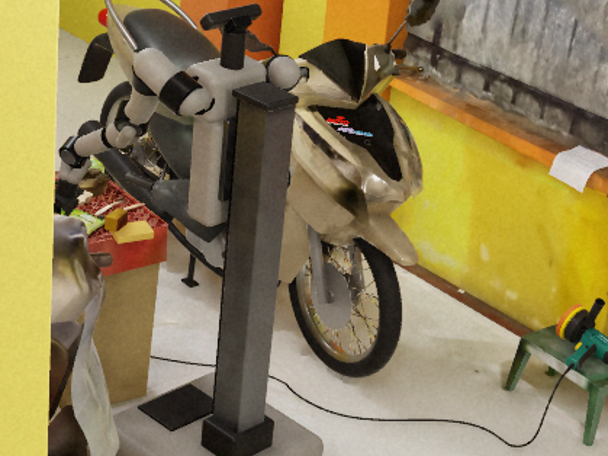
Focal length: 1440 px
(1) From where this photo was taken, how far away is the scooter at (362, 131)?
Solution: 4.38 meters.
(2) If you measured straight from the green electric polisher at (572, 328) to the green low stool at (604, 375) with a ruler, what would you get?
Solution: 0.19 meters.
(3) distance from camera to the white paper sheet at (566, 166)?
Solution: 4.69 meters.
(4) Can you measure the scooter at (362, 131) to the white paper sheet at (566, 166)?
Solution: 0.75 meters.
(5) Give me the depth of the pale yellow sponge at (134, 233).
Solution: 4.06 meters.
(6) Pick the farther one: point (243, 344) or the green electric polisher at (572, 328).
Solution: The green electric polisher at (572, 328).
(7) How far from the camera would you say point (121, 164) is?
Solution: 5.28 meters.
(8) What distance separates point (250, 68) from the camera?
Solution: 3.58 meters.
